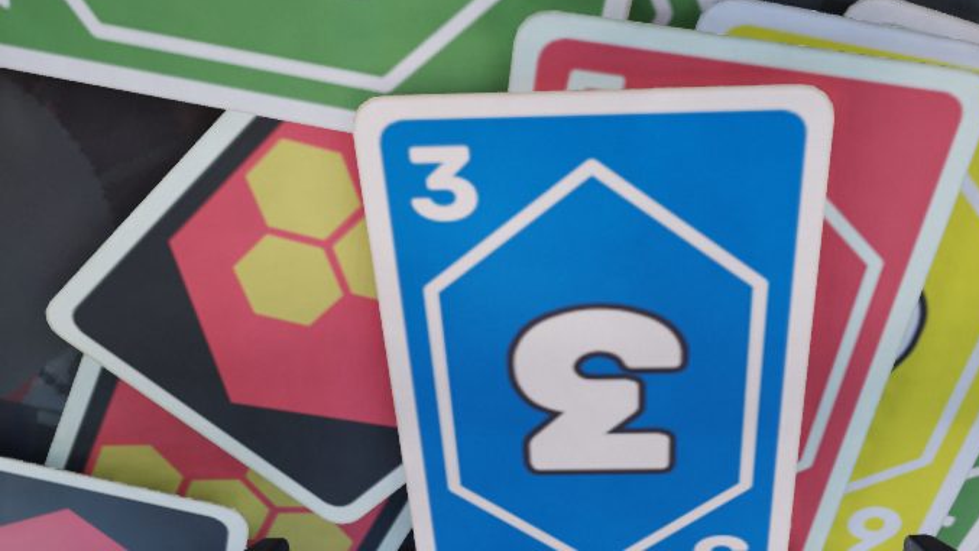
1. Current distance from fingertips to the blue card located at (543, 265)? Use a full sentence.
The blue card located at (543, 265) lies roughly 0.038 m from the fingertips.
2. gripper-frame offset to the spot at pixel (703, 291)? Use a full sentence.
The TCP reaches the spot at pixel (703, 291) after a tool-frame translation of 0.014 m to the right, 0.029 m up and 0.018 m forward.
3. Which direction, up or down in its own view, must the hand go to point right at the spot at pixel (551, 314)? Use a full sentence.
In the wrist camera image, pointing straight at the spot at pixel (551, 314) requires the gripper to move up.
